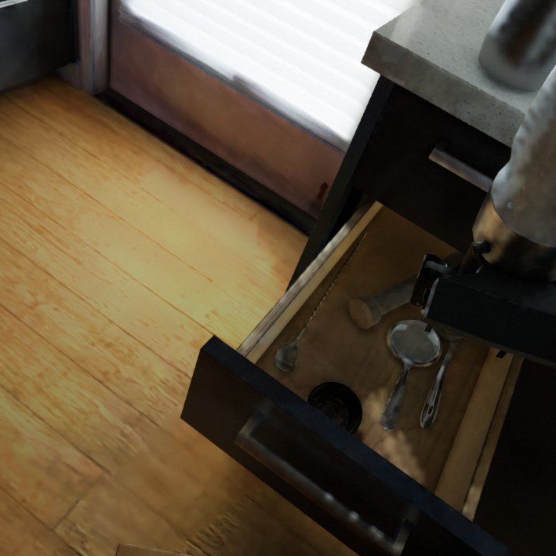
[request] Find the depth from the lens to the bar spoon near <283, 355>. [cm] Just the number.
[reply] 61.8
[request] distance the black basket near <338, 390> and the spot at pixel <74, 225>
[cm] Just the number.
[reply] 108.9
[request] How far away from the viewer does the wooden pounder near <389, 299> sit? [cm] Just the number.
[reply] 67.7
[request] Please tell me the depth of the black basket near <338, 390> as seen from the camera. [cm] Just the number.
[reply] 59.6
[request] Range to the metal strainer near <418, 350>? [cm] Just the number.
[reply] 64.8
